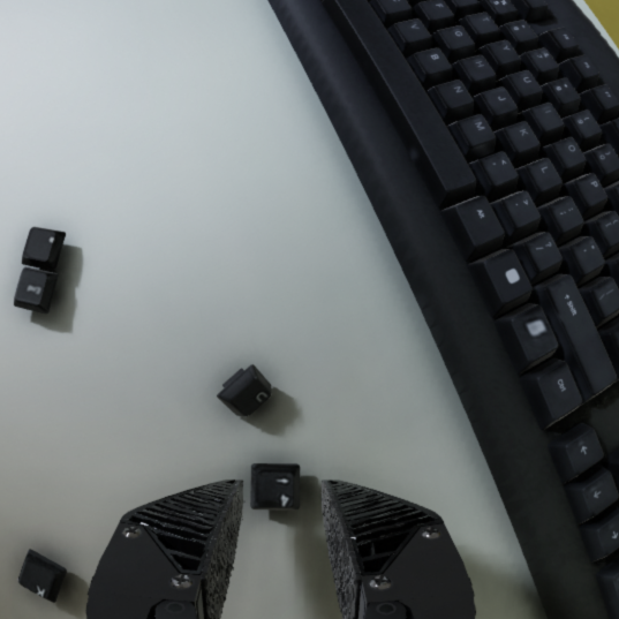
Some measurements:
Can you measure the black keyboard at (536, 208) to the black keycap at (264, 491), in inches? Roughly is fine. Just the number.
=> 6
Please estimate how far the spot at pixel (606, 110) lies from the spot at pixel (405, 214). In inches, please. Roughly is fine. Just the number.
=> 5
Say the depth of the black keyboard at (536, 208). In inches, please. Roughly is fine. Just the number.
=> 8
Please determine how far apart the spot at pixel (356, 558) and the spot at pixel (616, 229) are. In inches, please. Roughly is fine. Just the number.
=> 7
Using depth, how far is the spot at pixel (506, 265) from the spot at pixel (299, 498), in inches? Roughly is fine. Just the number.
=> 5
